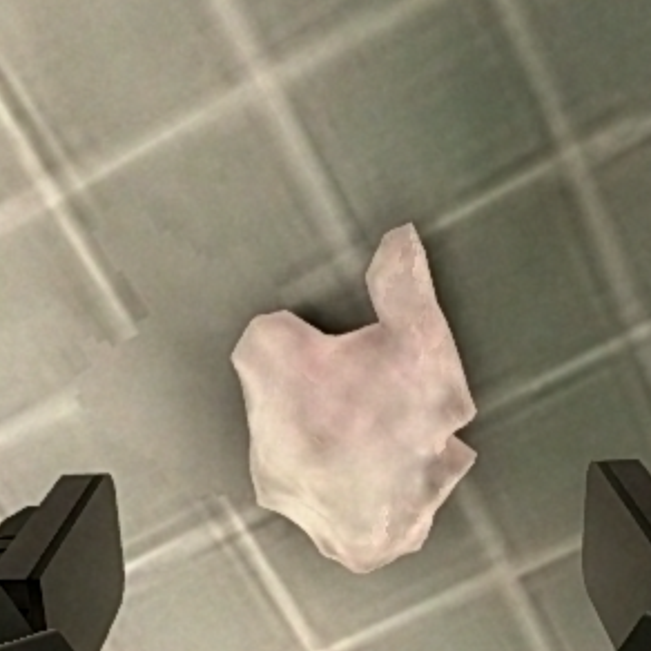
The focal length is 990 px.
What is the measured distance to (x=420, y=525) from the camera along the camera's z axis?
0.19 metres

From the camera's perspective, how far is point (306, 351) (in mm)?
187

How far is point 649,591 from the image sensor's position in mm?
118

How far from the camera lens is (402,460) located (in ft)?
0.61

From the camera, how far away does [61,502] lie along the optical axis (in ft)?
0.45
